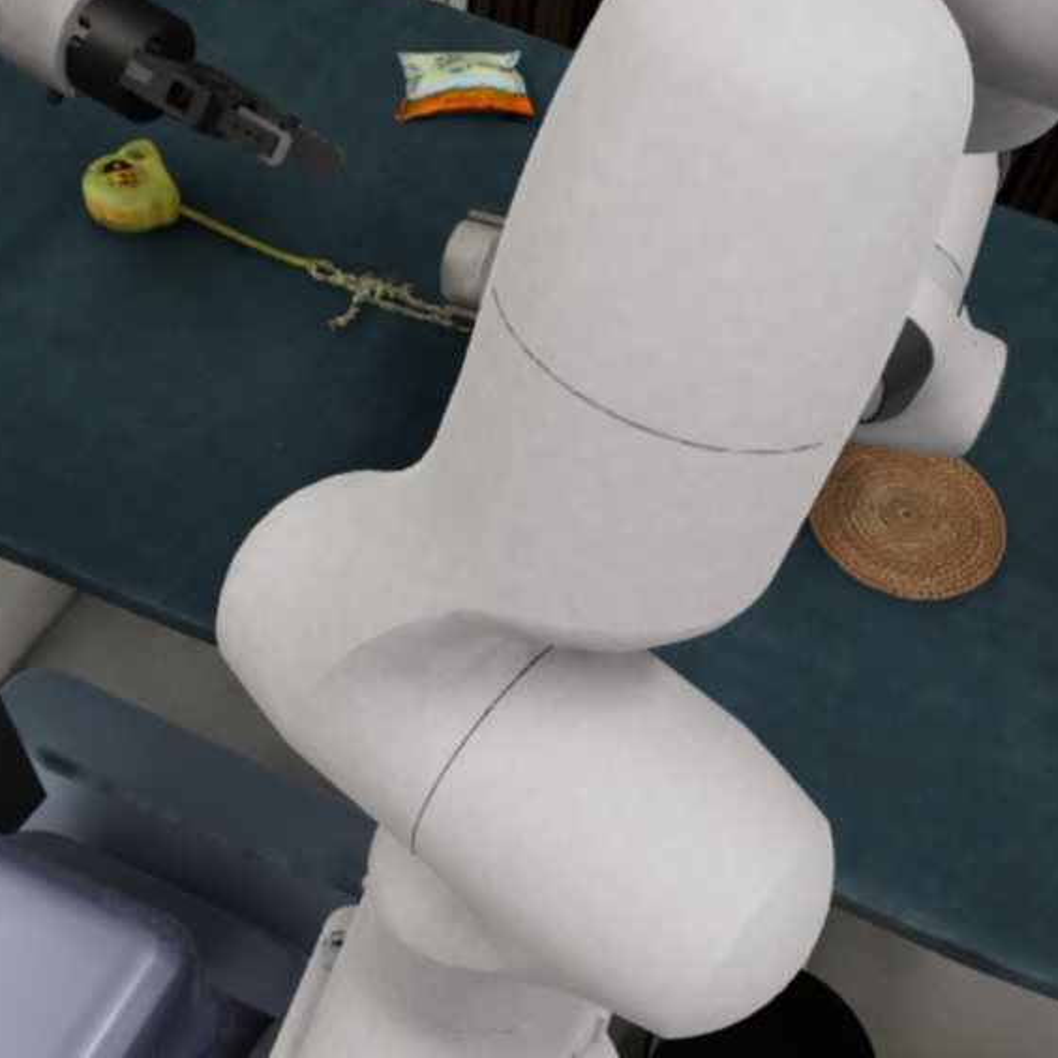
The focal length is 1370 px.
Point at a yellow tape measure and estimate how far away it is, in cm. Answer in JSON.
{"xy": [122, 186], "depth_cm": 106.2}
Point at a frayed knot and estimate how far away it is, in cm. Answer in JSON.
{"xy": [364, 289], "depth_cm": 107.4}
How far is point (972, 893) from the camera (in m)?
0.868
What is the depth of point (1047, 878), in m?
0.882
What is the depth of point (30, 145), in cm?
112.2
